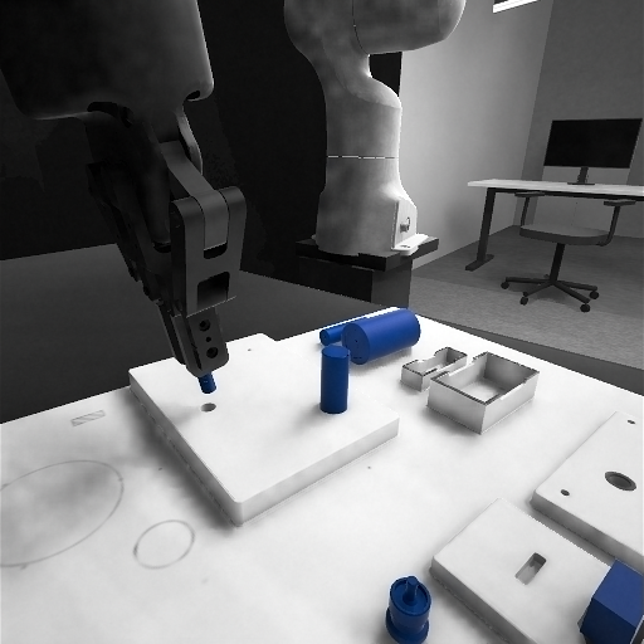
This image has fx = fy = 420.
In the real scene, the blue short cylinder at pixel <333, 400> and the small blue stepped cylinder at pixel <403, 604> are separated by 11.2 cm, point to point.
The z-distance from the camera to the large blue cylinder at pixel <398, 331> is 32.8 cm.
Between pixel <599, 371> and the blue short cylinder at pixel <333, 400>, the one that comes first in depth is the blue short cylinder at pixel <333, 400>.
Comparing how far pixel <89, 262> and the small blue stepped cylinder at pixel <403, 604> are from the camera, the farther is pixel <89, 262>.
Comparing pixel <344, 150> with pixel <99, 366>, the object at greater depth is pixel <344, 150>.
